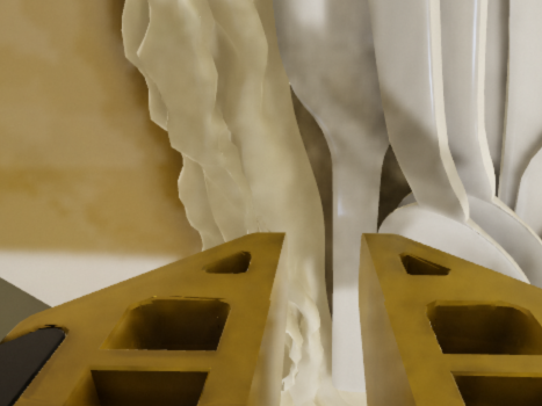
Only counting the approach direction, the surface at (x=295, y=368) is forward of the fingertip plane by 16 mm.
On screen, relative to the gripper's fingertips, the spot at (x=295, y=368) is lower.
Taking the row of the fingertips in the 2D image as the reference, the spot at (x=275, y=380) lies below it.
